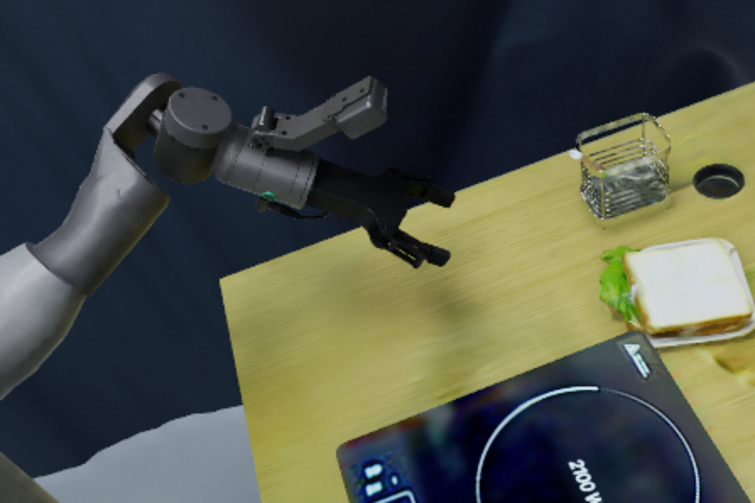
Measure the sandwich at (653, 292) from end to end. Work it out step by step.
Physical size ≈ 15.4 cm
Edge pixels: (599, 295), (742, 288)
Size in pixels = √((742 − 599)² + (295 − 288)²) = 143 px
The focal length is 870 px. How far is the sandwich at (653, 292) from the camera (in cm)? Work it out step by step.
Depth = focal length × physical size ÷ size in pixels = 870 × 15.4 ÷ 143 = 93.7 cm
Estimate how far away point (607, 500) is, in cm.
81.0
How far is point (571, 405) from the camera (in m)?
0.881
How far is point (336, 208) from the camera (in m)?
0.840
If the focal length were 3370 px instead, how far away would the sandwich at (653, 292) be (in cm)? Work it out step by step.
Depth = focal length × physical size ÷ size in pixels = 3370 × 15.4 ÷ 143 = 362.9 cm
